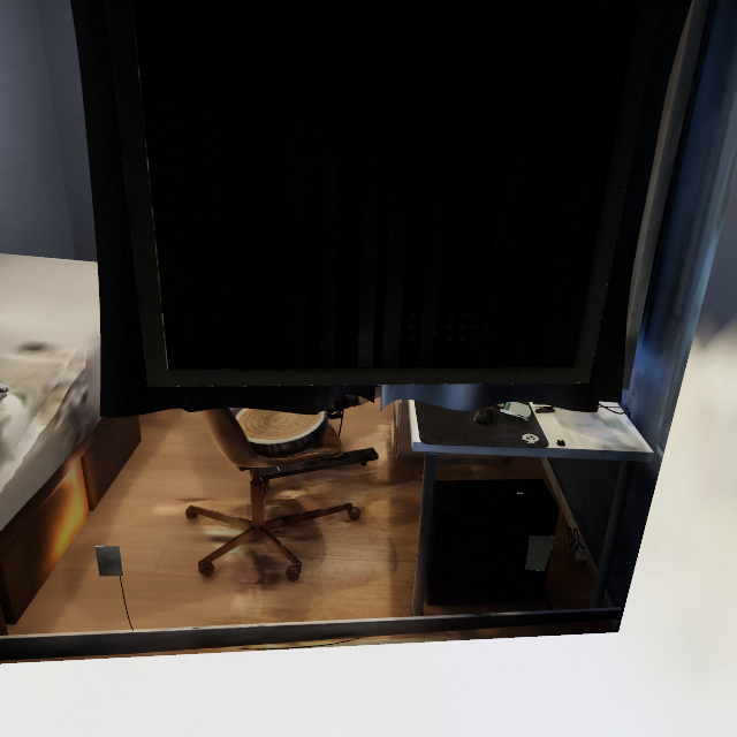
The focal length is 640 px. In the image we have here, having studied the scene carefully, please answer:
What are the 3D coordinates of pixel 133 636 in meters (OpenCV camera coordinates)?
(-0.765, 0.870, 2.080)

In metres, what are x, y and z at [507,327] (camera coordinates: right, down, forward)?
(0.381, -0.112, 1.757)

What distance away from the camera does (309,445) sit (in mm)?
2401

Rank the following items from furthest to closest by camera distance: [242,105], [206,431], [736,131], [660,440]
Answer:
[206,431], [660,440], [736,131], [242,105]

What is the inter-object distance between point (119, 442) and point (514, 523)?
1891mm

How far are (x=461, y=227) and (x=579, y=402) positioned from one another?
669 mm

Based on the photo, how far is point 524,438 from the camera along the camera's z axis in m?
2.024

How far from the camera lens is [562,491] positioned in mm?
2979

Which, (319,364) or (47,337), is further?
(47,337)

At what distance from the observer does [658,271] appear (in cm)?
206.9

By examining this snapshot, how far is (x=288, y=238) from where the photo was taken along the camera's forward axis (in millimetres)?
1608

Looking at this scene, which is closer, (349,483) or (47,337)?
(47,337)

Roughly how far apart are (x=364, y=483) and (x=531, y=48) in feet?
6.860

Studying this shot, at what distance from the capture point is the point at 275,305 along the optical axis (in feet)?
5.474

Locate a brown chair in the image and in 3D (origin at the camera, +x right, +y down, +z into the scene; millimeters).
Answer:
(213,418), at (-542, 175, 2239)

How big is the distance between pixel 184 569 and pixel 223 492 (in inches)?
20.65

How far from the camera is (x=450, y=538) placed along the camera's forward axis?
224.3 cm

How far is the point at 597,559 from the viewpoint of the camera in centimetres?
250.7
